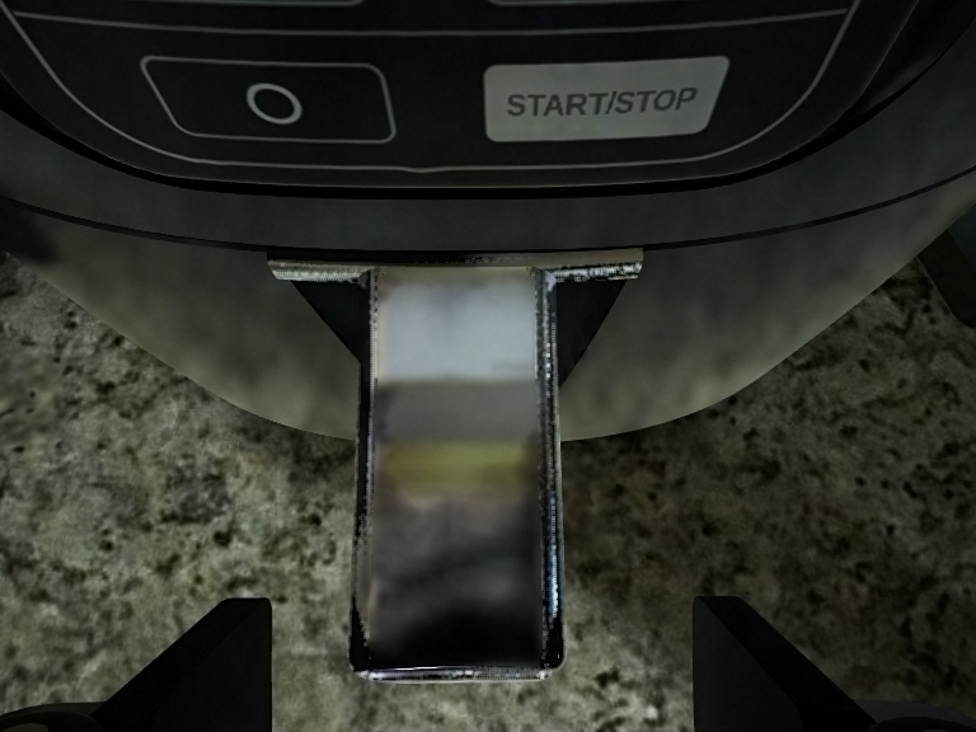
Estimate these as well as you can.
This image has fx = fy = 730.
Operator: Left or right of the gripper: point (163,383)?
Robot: Left
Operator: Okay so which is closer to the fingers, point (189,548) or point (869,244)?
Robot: Point (869,244)
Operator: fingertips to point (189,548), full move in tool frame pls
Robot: Left 103 mm, then down 16 mm, then forward 147 mm
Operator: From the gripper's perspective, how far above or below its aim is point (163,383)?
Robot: Up 41 mm
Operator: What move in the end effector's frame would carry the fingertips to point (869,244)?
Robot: Right 61 mm, then up 63 mm, then forward 8 mm
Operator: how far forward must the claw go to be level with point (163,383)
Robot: 165 mm
